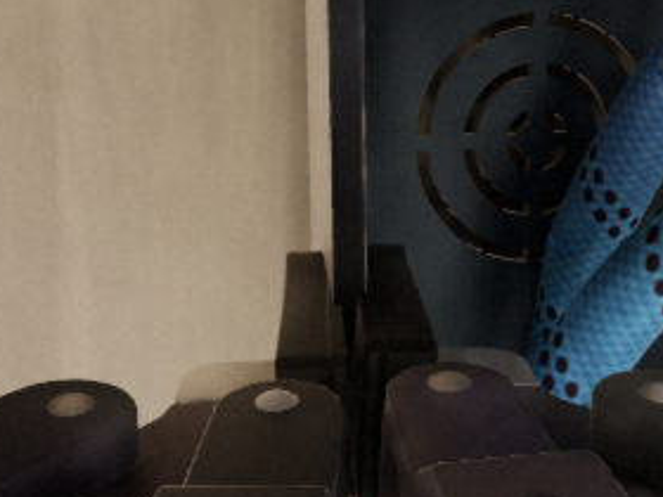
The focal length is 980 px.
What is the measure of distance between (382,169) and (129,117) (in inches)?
1.83

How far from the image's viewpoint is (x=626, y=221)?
0.528 feet

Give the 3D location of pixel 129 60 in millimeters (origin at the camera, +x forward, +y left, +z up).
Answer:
(170, 36, 33)

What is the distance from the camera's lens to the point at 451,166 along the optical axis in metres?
0.17

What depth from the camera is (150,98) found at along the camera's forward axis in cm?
17.3

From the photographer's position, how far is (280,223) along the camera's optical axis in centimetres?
18.5

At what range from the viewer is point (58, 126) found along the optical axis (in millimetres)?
172

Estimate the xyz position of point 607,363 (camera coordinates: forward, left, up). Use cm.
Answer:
(14.4, -4.0, -1.6)

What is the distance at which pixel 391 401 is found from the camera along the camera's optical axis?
9.1 cm

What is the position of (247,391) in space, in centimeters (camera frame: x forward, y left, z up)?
(9.5, 0.8, -1.4)

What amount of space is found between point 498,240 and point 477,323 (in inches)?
0.62

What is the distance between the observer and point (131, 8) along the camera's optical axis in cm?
16.8

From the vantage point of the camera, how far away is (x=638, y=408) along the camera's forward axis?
8.5 cm

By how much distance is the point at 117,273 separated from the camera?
0.18 metres
